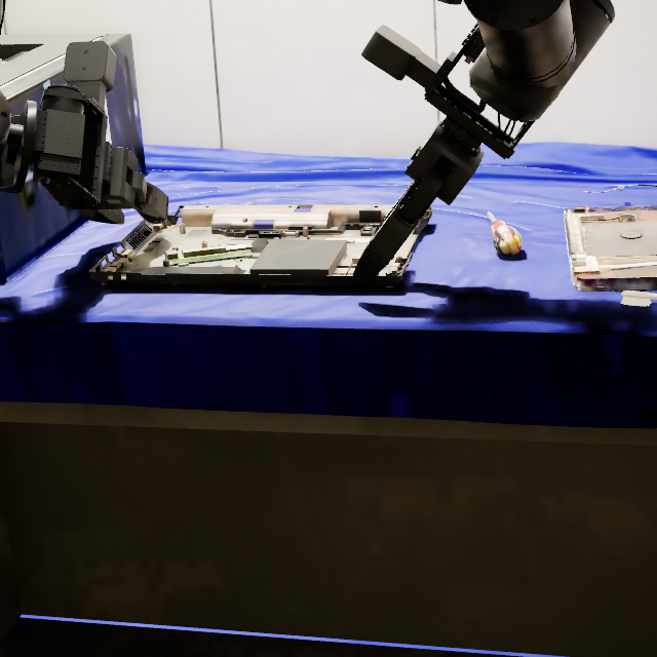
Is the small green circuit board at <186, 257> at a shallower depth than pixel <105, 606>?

yes

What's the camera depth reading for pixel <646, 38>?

6.1 ft

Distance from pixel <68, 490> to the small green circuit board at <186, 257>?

2.5 ft

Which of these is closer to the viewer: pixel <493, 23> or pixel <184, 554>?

pixel <493, 23>

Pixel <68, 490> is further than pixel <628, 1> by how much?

1.5 ft

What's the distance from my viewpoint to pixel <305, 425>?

5.0 ft

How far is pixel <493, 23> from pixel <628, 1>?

2.5 ft

